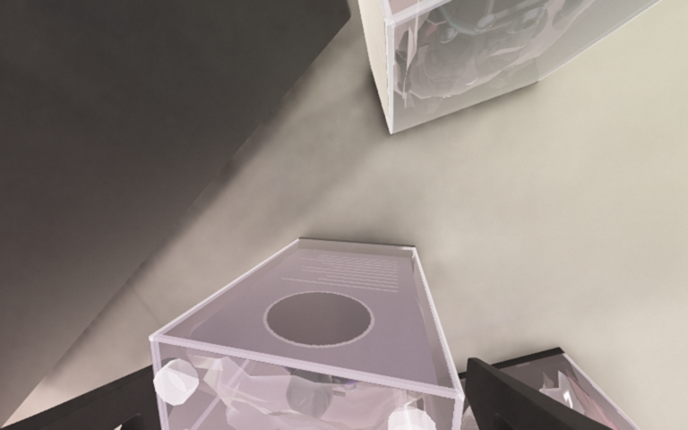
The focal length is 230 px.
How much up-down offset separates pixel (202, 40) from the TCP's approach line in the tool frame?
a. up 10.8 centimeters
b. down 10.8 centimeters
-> a.
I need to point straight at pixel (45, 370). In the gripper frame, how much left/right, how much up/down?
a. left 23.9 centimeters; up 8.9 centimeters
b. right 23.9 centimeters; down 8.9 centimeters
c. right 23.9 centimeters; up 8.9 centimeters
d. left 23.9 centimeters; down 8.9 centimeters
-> d.
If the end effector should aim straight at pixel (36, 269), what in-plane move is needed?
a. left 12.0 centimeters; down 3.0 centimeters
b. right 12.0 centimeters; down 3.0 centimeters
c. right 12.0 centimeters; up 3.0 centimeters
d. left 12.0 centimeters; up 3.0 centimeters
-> d.
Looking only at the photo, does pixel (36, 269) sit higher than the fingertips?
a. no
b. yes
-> b.
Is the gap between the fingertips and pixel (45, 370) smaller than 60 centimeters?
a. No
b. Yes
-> b.
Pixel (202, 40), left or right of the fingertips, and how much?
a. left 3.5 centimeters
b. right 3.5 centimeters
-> a.
